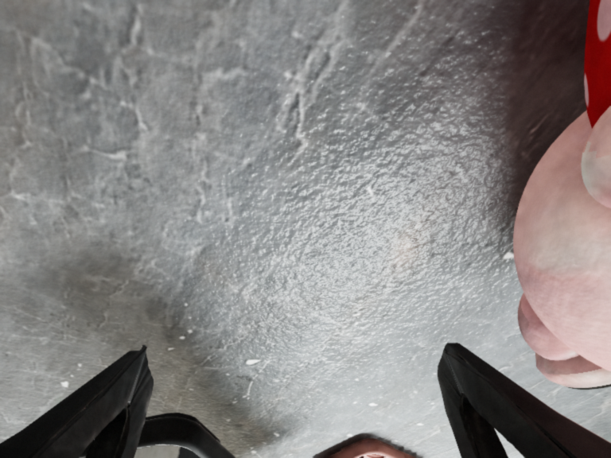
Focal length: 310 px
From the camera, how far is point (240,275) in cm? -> 16 cm.
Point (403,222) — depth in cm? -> 15 cm.
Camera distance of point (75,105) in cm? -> 11 cm.
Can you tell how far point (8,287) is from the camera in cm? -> 16 cm.
